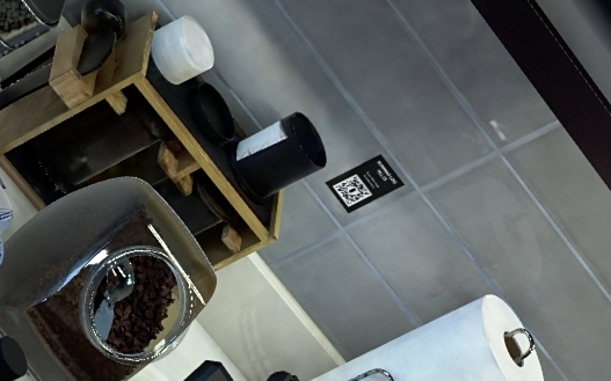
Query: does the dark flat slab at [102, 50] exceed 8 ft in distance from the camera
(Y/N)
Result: Y
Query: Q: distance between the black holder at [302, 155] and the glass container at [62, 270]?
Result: ~1.2 ft
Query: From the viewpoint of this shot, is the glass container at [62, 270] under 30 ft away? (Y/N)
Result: Y
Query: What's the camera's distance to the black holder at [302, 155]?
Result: ~11.4 ft
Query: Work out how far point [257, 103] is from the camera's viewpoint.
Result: ~11.8 ft
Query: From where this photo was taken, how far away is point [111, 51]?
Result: ~11.1 ft
